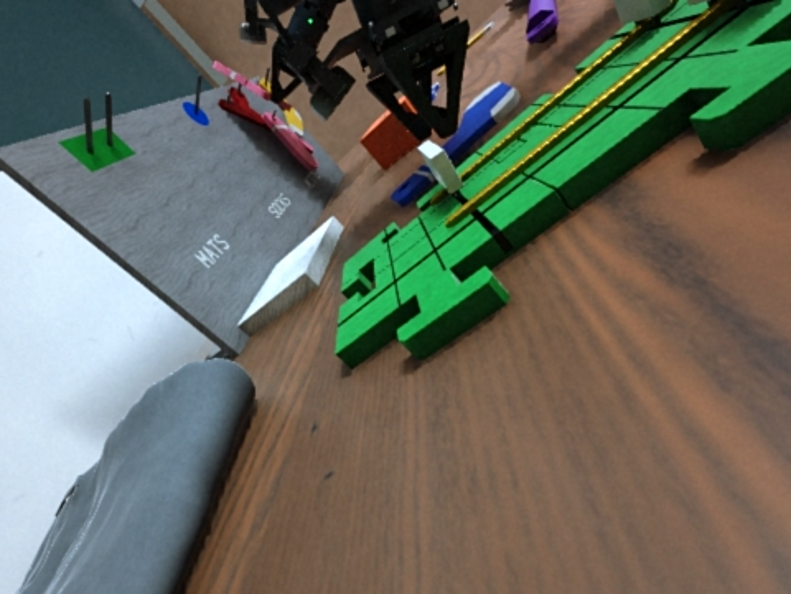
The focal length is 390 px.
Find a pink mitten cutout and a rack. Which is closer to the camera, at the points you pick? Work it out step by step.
Pink mitten cutout: pixel (297, 149), depth ≈ 76.1 cm
Rack: pixel (238, 210), depth ≈ 56.1 cm
Comparison: 56.1 < 76.1
Closer to the camera: rack
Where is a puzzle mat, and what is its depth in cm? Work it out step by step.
Position in the image: (421, 292)
Edge pixels: (338, 357), (542, 184)
Apparent size = √((542 − 338)² + (357 − 184)²) = 267 px
Actual size ≈ 13.0 cm
Depth = focal length × actual size ÷ apparent size = 390 × 13.0 ÷ 267 = 19.0 cm
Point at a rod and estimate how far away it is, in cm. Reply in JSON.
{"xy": [697, 28], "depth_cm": 17.2}
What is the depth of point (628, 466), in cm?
8.9
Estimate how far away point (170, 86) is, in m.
1.55
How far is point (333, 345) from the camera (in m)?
0.26
